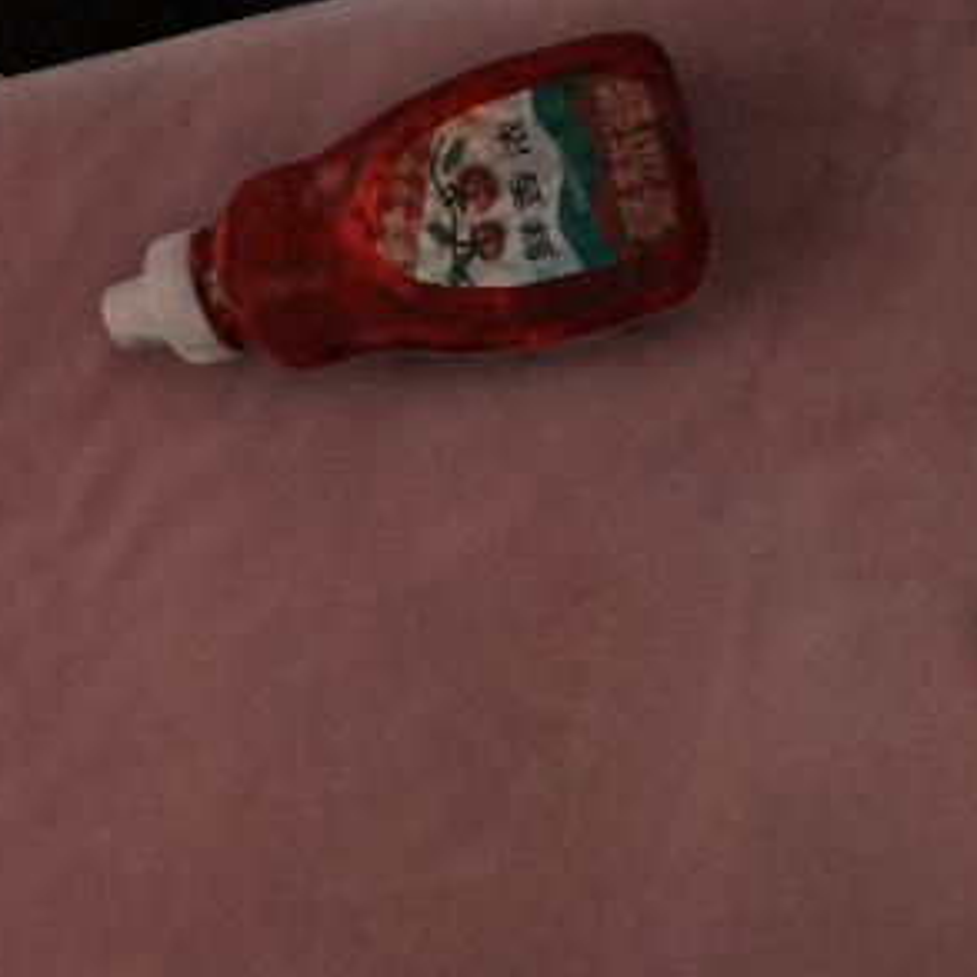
Q1. Quick check: width of the red ketchup bottle located at <488, 165>?
A1. 2.9 inches

Q2. Roughly how long would you say the red ketchup bottle located at <488, 165> is?
A2. 5.5 inches

